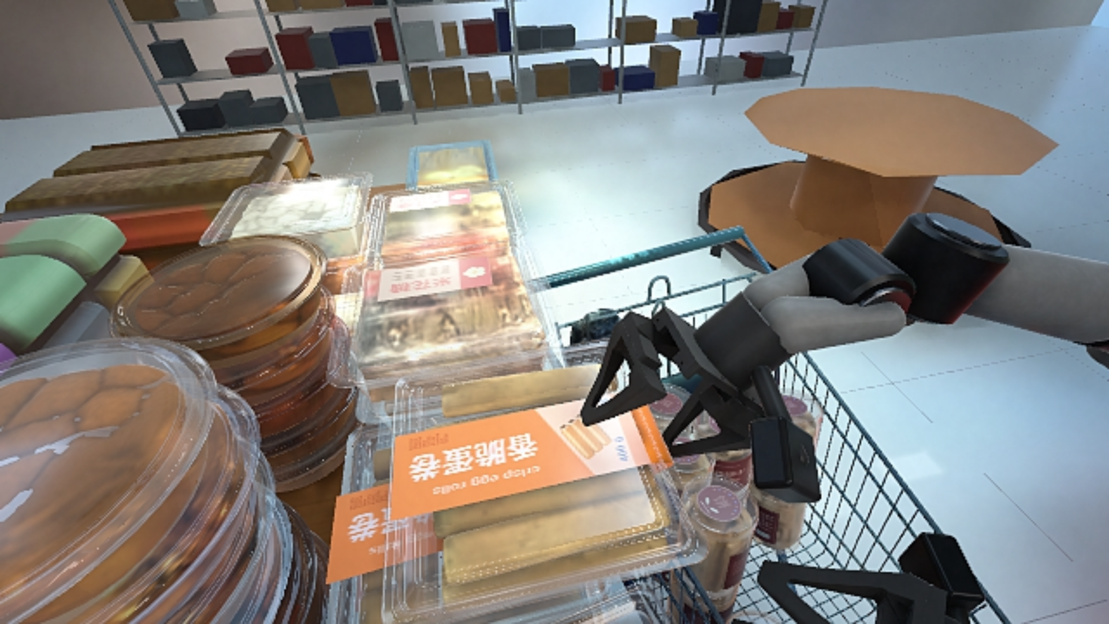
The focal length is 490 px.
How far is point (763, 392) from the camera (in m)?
0.317
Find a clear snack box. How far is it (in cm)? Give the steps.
Pixel: (465, 312)
Edge pixels: (329, 353), (545, 274)
Size in pixels = sqrt((545 - 329)^2 + (353 - 274)^2) = 230 px
Physical size: about 24.0 cm
Distance from the camera = focal length * physical size / size in pixels = 490 * 24.0 / 230 = 51.1 cm
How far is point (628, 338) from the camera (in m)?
0.343
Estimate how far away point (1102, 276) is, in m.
0.337
